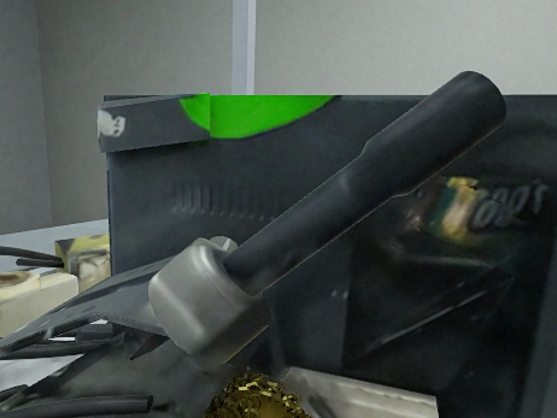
Input: What's the difference between how far the spot at column 193, row 149 is and how far the spot at column 158, row 383 is from the camera, in millimeters?
Output: 27 millimetres
Input: What's the difference between how far the spot at column 298, row 376 is and how far the spot at column 112, row 411 is from the camera, in millimeters?
Output: 30 millimetres
Input: What's the camera's distance to the spot at column 435, row 308, in millimeters?
Output: 127 millimetres
Input: Compute the depth of the spot at column 311, row 398 in camera coordinates. Use millimeters.
Output: 129 millimetres
Input: distance from camera to the spot at column 478, row 176, in millimeters?
Output: 118 millimetres
Input: distance from the spot at column 311, row 398 to the spot at column 193, row 149, in millimeters?
Output: 123 millimetres
